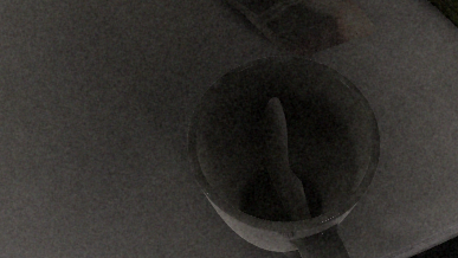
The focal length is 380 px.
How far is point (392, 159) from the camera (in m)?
0.225
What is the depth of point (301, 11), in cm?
26.6
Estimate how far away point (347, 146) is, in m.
0.161
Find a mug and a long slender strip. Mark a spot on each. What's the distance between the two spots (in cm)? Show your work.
Mug: at (221, 150), depth ≈ 17.8 cm
Long slender strip: at (277, 136), depth ≈ 15.9 cm
Offset in the image plane ≈ 2.4 cm
Depth offset = 17.8 - 15.9 = 1.9 cm
Total distance = sqrt(offset in the image plane^2 + depth offset^2) = sqrt(2.4^2 + 1.9^2) = 3.1 cm
